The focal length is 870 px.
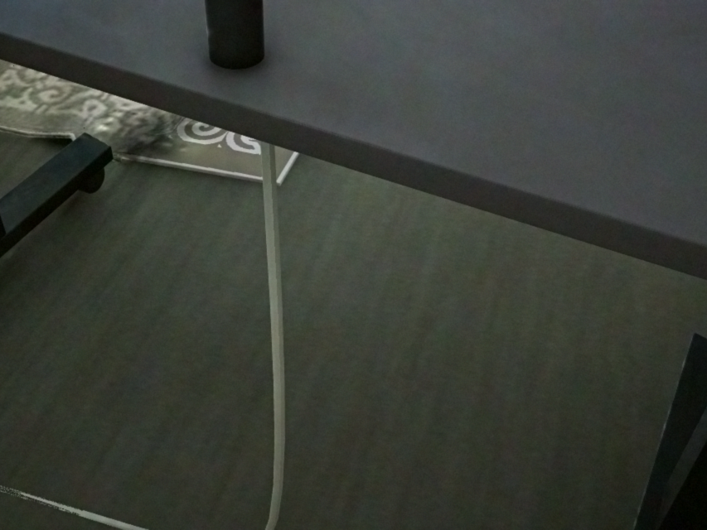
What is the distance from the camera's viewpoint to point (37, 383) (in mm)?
1177

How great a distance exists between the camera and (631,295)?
131.2 centimetres

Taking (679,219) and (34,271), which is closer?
(679,219)

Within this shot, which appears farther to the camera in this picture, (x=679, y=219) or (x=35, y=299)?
(x=35, y=299)

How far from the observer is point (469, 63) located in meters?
0.471

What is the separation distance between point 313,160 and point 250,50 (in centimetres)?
109.1

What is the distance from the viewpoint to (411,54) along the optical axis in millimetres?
476

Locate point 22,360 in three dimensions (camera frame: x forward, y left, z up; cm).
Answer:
(120.5, 45.8, -13.3)

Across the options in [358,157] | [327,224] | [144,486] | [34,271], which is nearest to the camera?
[358,157]

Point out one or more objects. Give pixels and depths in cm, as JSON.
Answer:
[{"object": "white power cable", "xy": [270, 211], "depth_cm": 52.9}]

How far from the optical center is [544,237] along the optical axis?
1.403m

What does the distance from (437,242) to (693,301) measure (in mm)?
392

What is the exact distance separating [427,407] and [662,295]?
0.422 metres

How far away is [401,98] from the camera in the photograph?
0.445m

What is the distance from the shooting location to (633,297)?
1.308 metres

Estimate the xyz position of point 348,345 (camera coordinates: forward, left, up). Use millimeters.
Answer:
(1233, 7, -114)

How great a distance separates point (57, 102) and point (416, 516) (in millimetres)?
1072

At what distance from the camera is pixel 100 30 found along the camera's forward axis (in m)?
0.485
